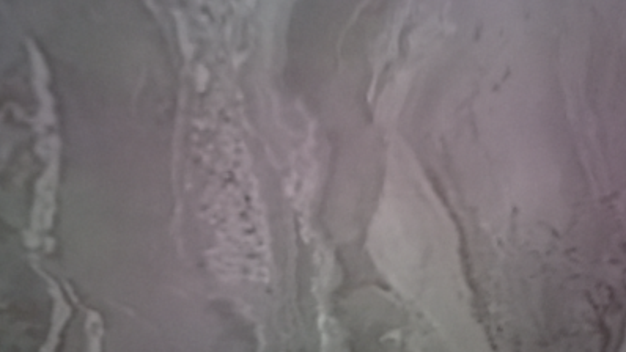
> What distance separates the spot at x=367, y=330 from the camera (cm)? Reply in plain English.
Close to 14.6 cm.
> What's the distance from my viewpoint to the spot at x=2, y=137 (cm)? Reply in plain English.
Roughly 11.2 cm.
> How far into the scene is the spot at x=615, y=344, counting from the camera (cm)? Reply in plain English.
17.4 cm from the camera.
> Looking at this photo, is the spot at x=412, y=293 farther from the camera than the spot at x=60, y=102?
yes
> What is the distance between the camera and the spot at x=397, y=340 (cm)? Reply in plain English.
It's about 15.0 cm away.
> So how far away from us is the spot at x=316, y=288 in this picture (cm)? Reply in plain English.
Around 13.8 cm.
